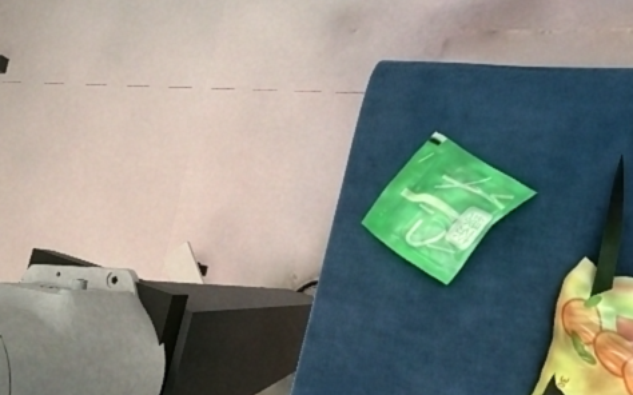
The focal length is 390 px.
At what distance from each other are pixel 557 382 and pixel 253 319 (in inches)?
13.54

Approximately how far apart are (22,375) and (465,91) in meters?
0.390

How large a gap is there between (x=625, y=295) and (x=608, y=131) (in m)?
0.117

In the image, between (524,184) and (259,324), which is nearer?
(524,184)

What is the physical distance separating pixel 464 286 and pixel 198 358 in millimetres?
268

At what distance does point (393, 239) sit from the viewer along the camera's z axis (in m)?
0.325

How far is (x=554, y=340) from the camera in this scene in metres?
0.281

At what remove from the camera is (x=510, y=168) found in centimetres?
32.7

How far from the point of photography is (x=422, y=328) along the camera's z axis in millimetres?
312

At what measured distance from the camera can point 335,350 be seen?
1.055 ft

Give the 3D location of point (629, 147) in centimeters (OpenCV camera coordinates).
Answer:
(21.1, -3.2, 31.3)

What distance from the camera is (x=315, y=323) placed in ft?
1.085

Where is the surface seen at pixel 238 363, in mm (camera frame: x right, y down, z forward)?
(-107, 222, 488)

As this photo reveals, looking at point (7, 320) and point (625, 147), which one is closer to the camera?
point (7, 320)

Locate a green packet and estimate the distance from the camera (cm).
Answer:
(442,236), 31.5 cm

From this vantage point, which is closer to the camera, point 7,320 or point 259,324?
point 7,320

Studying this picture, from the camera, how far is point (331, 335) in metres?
0.325

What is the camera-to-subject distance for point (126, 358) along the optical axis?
0.298 metres

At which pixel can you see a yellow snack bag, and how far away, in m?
(610, 376), 0.257 m
